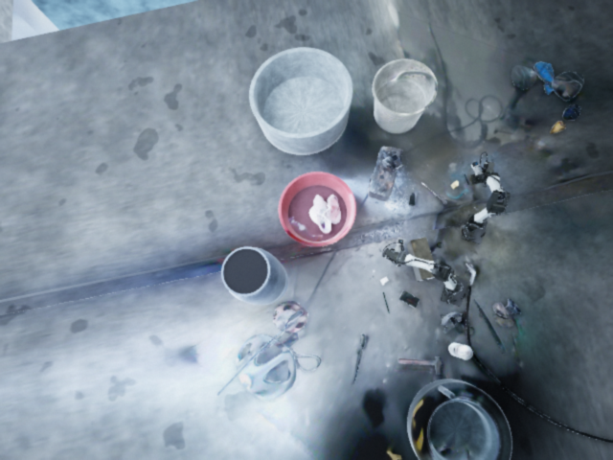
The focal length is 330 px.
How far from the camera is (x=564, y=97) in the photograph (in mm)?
2494

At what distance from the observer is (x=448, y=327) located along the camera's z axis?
2.144 m

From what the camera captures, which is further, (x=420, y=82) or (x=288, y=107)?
(x=288, y=107)

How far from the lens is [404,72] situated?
7.926ft

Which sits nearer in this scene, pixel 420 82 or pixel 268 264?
pixel 268 264

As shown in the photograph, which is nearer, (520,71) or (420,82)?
(420,82)

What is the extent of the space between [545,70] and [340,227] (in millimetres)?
2012

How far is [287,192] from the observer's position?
7.640 feet

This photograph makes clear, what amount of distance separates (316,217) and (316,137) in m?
0.553

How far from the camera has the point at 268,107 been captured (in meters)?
2.645

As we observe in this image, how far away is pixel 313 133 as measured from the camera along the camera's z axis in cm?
227.4

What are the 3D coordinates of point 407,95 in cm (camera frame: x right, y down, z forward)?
(79.2, -105.5, 259.9)

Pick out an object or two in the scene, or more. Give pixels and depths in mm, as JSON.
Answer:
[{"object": "white spray can", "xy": [465, 352], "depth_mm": 1957}, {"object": "grey spoked wheel", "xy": [264, 390], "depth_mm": 2149}, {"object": "red basin", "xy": [304, 195], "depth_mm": 2423}, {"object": "blue-grey cylindrical container", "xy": [255, 270], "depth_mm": 1740}, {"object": "round grey tub", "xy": [312, 83], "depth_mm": 2670}]

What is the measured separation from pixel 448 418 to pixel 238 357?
1.367 meters

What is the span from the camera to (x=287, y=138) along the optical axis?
90.70 inches

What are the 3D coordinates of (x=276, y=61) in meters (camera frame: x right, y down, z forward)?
(-0.225, -1.253, 2.472)

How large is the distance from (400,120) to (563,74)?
137.0 centimetres

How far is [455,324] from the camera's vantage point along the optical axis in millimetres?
2142
